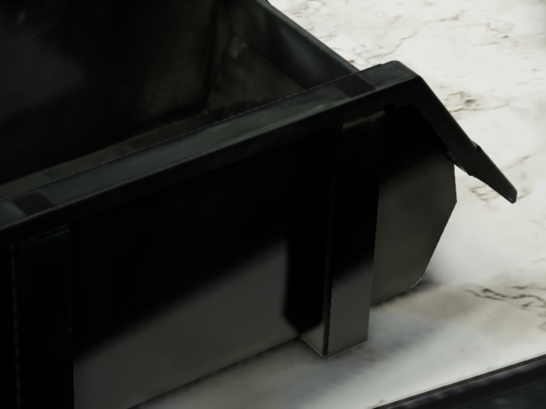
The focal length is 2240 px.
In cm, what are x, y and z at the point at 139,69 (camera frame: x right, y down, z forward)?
(-3.9, -3.9, 64.5)

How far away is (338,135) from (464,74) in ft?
0.539

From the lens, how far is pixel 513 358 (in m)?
0.586

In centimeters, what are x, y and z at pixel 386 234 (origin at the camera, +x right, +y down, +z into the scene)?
(3.0, 0.8, 58.6)

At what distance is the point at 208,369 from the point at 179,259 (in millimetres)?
42

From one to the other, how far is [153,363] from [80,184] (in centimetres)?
7.1

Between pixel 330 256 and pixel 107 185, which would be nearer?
pixel 107 185

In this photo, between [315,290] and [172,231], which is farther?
[315,290]

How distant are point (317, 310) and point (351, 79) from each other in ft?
0.218

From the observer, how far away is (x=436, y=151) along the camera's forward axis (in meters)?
0.580

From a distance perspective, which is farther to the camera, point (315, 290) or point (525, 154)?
point (525, 154)

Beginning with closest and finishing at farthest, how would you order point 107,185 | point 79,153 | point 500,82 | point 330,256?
point 107,185, point 330,256, point 79,153, point 500,82

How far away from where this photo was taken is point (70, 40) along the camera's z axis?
0.624 m

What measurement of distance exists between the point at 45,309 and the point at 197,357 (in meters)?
0.067

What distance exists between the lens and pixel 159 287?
0.544 meters

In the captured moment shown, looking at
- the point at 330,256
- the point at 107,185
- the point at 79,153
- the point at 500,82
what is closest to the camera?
the point at 107,185

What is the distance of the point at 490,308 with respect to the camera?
1.978 feet

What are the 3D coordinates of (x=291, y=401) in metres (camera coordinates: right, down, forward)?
(0.005, 0.050, 0.569)

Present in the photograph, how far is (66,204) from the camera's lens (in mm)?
499

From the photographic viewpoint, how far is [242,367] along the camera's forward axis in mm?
579

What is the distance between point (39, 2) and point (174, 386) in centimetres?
11.6

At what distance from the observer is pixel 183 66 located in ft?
2.149

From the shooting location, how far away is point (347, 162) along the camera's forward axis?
1.793 feet
